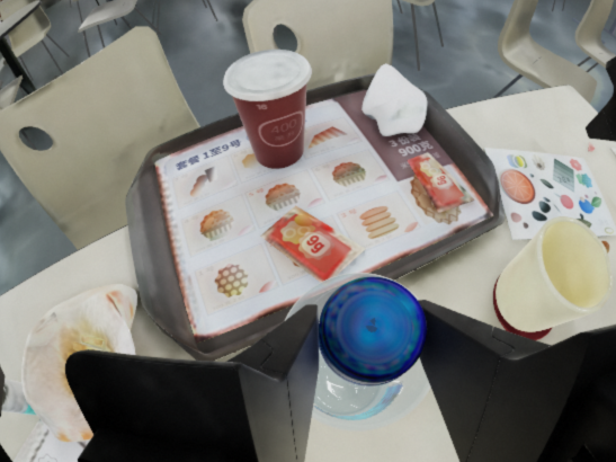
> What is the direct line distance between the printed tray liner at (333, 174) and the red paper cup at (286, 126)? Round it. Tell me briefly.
About 9 centimeters apart.
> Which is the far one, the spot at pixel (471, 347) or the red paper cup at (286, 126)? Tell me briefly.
It's the red paper cup at (286, 126).
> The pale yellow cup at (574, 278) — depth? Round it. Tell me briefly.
It's roughly 26 centimeters from the lens.
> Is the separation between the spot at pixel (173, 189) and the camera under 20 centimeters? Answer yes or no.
No.
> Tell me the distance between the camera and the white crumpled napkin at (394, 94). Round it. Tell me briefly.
It's 41 centimeters away.
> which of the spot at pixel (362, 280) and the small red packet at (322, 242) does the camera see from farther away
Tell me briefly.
Probably the small red packet at (322, 242).
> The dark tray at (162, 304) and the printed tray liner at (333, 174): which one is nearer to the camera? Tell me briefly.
I'd say the dark tray.
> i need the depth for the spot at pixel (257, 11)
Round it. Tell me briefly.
Estimated at 43 centimeters.
